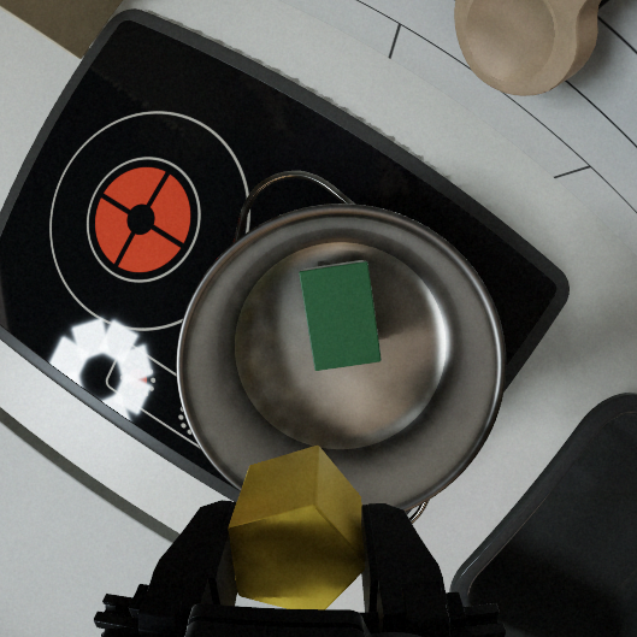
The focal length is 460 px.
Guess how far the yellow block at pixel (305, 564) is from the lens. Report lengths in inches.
4.4 in.
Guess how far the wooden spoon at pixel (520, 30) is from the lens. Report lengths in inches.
3.5 in.
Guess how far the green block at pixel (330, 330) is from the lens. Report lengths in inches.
6.7 in.
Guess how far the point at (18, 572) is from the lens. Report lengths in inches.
15.0 in.
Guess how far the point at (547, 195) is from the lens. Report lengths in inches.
8.0 in.
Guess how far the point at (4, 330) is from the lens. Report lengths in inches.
8.6 in.
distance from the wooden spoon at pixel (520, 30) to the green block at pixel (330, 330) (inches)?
4.7 in.
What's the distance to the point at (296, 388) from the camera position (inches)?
8.5 in.
